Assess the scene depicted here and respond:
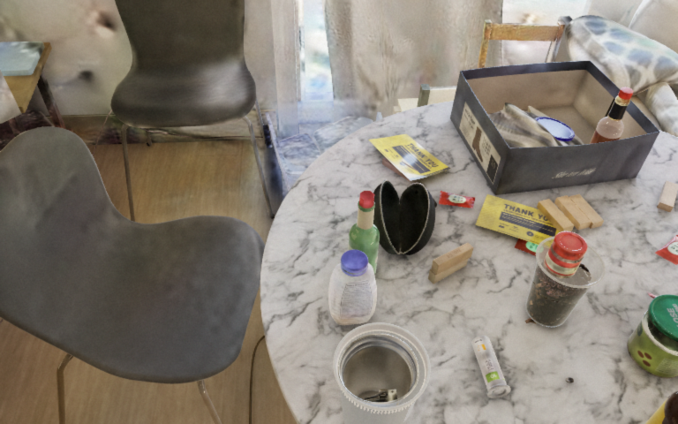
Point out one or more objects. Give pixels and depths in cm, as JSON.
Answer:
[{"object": "yellow packet", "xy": [432, 166], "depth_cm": 112.9}, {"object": "white bottle", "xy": [357, 307], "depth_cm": 83.1}, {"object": "chair", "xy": [135, 331], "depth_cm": 120.7}, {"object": "green lidded container", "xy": [652, 342], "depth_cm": 78.8}]

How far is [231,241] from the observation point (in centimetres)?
137.0

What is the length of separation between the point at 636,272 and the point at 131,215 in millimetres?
1631

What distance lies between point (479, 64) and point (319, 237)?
1296 mm

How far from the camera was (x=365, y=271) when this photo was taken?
2.581 feet

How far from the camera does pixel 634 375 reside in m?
0.817

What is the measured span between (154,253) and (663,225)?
1115 millimetres

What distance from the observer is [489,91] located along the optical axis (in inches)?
48.84

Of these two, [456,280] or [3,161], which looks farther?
[3,161]

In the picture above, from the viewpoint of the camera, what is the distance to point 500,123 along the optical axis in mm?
1139

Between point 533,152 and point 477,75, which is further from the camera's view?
point 477,75

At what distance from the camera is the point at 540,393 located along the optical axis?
79.5 cm

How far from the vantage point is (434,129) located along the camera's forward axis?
48.72 inches

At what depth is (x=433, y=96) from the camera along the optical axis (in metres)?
1.783

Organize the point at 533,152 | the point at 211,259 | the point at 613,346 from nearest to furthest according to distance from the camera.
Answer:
the point at 613,346 < the point at 533,152 < the point at 211,259

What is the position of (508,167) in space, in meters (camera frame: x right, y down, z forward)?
(0.315, -0.083, 1.037)

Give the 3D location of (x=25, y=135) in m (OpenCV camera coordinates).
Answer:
(-0.640, -0.156, 1.134)

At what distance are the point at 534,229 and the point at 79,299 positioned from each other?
0.976 m
